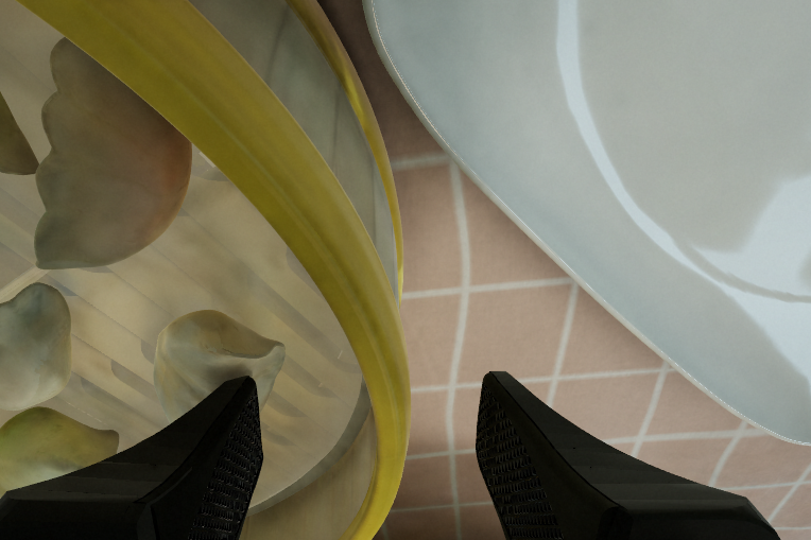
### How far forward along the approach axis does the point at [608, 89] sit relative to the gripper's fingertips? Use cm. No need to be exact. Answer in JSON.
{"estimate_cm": 2}

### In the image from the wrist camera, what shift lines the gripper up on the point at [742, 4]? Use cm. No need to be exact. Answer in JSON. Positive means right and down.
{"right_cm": 8, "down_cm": -9}

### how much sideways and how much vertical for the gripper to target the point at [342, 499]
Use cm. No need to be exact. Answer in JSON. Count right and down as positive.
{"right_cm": -1, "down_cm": 4}

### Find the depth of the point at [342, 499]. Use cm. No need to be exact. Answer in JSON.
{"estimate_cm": 18}

